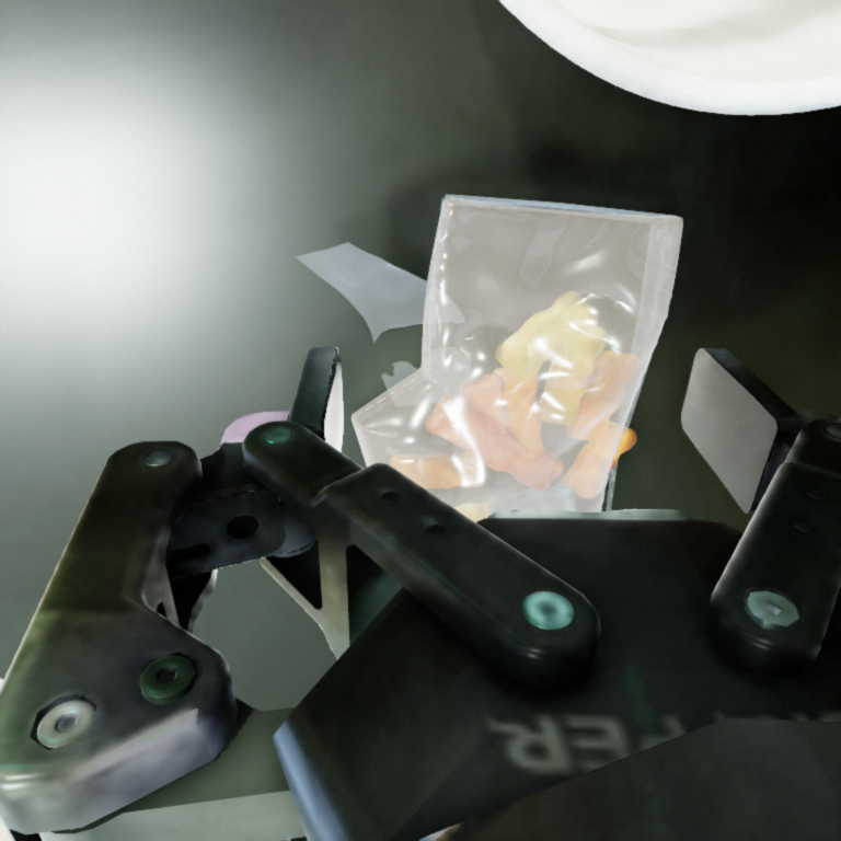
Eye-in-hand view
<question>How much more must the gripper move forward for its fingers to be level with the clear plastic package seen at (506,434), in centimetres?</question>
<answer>I'd say 1.8 cm.</answer>
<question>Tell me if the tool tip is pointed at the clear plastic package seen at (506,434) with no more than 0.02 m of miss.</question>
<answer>Nope</answer>
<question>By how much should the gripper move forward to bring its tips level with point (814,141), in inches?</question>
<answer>That'd be 1.5 in.</answer>
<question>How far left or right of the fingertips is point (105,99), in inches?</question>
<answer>Around 3.9 in left.</answer>
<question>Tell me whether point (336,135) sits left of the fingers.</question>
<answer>Yep</answer>
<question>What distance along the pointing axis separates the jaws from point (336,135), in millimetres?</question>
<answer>About 35 mm.</answer>
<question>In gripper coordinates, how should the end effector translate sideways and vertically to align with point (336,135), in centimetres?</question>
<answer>You'd move 4.2 cm left and 5.0 cm up.</answer>
